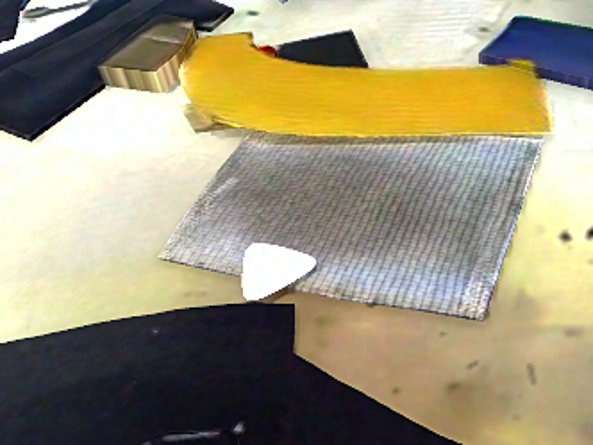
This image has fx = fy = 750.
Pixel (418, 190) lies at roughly 487 millimeters from the camera.
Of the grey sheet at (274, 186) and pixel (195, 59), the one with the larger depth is pixel (195, 59).
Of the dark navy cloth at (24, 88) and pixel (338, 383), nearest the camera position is pixel (338, 383).
